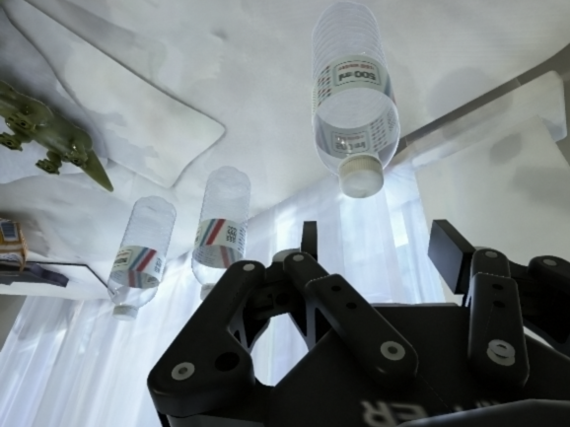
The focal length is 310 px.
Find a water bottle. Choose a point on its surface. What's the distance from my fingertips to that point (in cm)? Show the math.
Where the fingertips would meet: at (371, 232), depth ≈ 17.0 cm
Water bottle: at (349, 77), depth ≈ 21.3 cm
Forward = object depth - fingertip depth = 21.3 - 17.0 = 4.3 cm
Right of the fingertips ≈ -0.7 cm
Down from the fingertips ≈ -10.8 cm
Straight-line distance = √(forward² + right² + down²) = √(4.3² + (-0.7)² + (-10.8)²) = 11.6 cm
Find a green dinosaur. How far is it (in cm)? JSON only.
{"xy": [41, 125], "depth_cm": 33.9}
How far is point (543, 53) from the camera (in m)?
0.325
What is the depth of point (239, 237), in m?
0.396
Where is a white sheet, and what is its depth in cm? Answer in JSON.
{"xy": [106, 94], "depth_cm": 34.8}
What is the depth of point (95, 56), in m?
0.313
